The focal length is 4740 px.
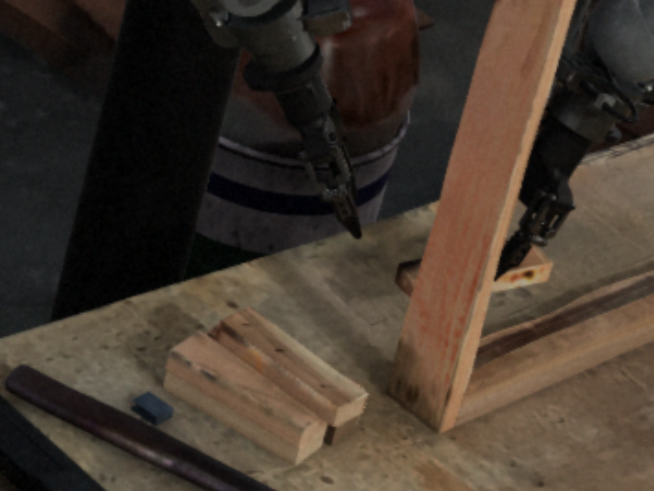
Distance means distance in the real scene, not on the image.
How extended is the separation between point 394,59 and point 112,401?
3.649 ft

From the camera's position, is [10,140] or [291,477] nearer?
[291,477]

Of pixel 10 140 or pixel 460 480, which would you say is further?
pixel 10 140

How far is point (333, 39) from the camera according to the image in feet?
17.846

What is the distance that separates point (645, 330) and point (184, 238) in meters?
0.552

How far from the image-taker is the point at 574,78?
455.4cm

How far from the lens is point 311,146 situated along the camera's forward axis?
14.949 feet

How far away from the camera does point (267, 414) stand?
4470 mm

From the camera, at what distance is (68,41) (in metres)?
6.370

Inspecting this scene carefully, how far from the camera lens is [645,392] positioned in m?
4.715

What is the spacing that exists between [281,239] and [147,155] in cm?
62.4

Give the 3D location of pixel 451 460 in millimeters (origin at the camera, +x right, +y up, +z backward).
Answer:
(119, -206, -4546)

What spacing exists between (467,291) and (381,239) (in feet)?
1.153

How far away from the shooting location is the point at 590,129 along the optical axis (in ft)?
15.078

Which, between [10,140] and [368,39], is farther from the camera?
[10,140]

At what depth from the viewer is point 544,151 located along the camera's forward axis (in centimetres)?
462.3

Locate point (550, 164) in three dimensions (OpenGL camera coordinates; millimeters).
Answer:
(218, 79, -4622)
